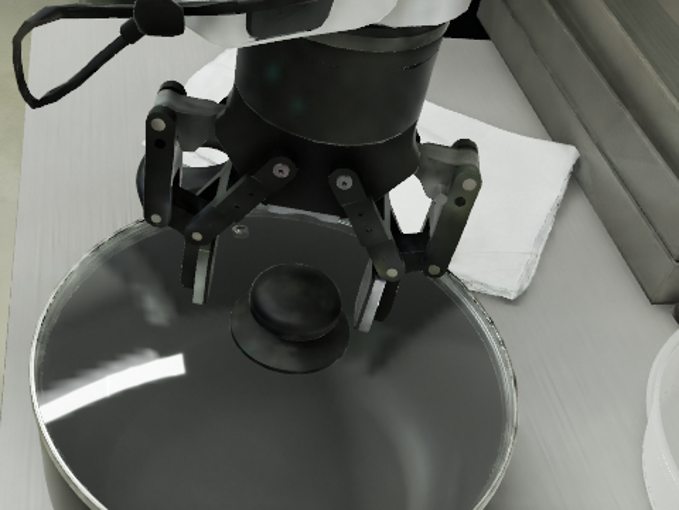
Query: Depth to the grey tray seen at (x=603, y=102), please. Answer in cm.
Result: 77.4 cm
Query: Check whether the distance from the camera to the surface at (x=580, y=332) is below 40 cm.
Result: no
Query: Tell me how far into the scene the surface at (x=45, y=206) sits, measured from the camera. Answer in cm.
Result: 66.6 cm
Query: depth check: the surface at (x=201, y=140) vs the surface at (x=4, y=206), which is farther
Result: the surface at (x=4, y=206)
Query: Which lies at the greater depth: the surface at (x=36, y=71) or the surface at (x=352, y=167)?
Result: the surface at (x=36, y=71)
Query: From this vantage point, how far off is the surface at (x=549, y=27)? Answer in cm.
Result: 86.3 cm
